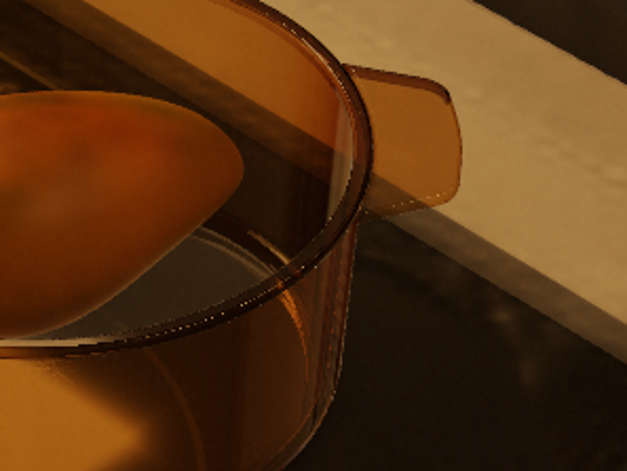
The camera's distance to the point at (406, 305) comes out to 60 cm.
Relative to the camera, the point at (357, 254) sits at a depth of 61 cm.
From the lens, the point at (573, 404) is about 59 cm away.
